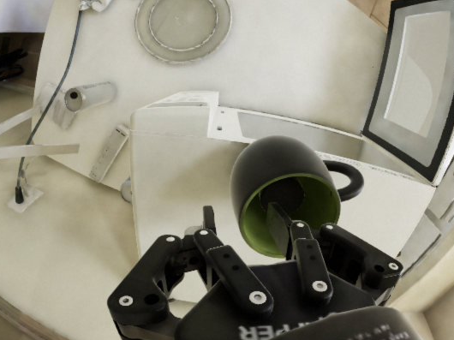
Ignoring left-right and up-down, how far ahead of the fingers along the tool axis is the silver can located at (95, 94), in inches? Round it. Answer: 13 inches.
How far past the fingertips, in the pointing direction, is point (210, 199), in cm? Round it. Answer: About 13 centimeters along the axis.
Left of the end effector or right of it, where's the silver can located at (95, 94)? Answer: Hmm, left.
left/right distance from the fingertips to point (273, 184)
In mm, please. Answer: Approximately 34 millimeters right.
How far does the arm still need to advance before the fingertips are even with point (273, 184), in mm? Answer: Something like 23 millimeters.
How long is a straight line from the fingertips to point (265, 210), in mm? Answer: Distance is 45 millimeters.
